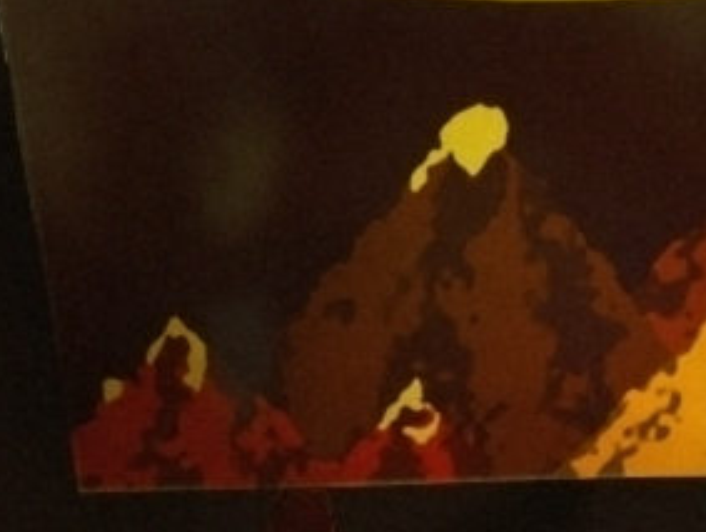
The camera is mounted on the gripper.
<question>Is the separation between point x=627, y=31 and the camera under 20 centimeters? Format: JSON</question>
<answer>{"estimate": true}</answer>
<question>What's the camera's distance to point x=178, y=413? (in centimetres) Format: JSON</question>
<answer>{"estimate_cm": 15.0}</answer>
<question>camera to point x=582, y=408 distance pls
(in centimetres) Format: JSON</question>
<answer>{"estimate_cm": 15.3}</answer>
